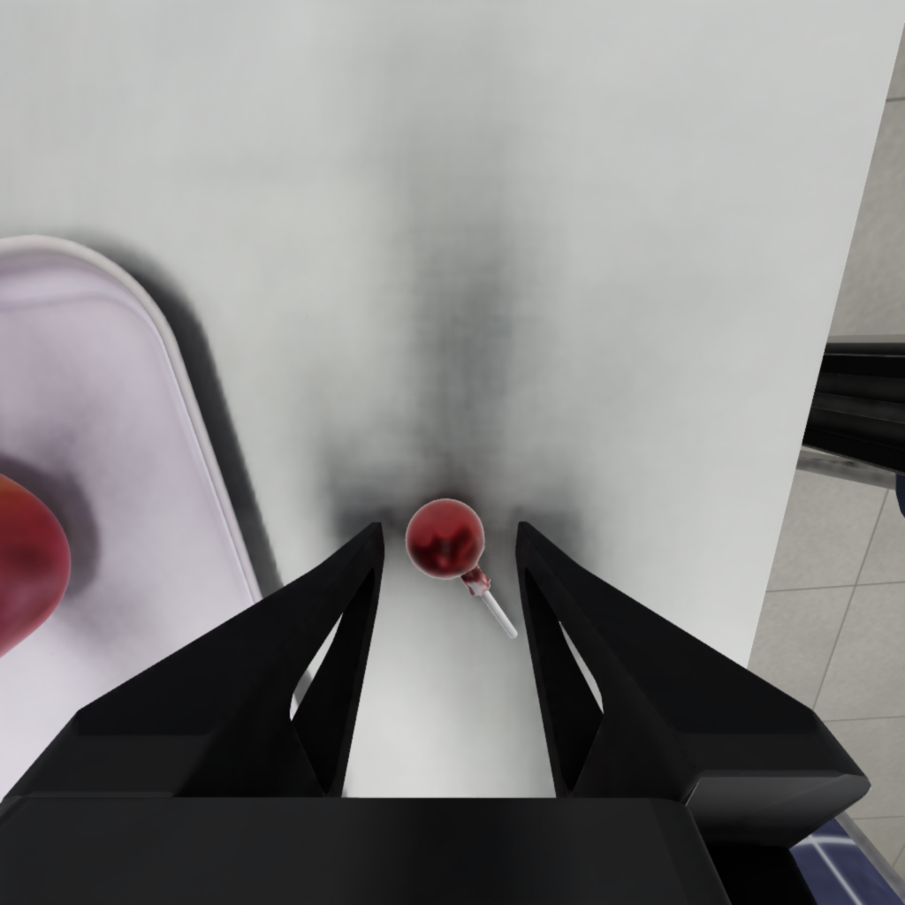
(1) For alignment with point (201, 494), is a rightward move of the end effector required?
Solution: No
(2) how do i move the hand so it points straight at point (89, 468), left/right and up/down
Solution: Left by 13.1 centimetres, up by 1.6 centimetres
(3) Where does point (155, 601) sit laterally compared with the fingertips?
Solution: Left by 12.3 centimetres
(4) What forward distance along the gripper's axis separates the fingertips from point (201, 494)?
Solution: 1.6 centimetres
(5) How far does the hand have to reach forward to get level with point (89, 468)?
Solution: 1.7 centimetres
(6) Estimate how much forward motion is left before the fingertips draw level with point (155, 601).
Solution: 0.7 centimetres
